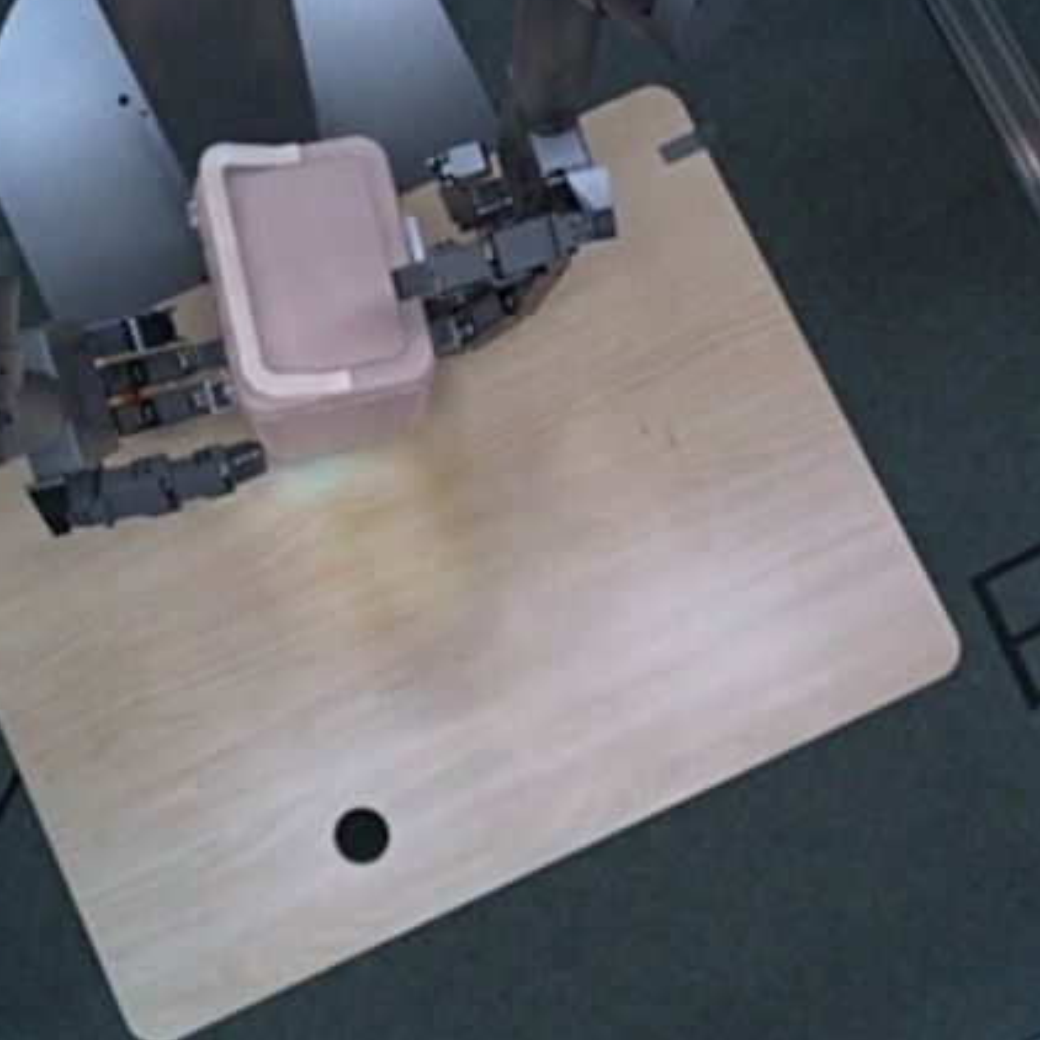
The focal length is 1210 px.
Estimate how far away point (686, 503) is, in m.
1.08
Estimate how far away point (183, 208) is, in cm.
126.7
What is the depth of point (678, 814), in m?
1.61
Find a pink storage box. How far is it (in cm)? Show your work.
Location: (343, 348)
Opposite edges: (288, 145), (348, 445)
Span in the image = sqrt((348 - 288)^2 + (445 - 145)^2) = 306 px
Real span: about 24.5 cm
Depth = focal length * real span / span in the image = 1210 * 24.5 / 306 = 96.9 cm
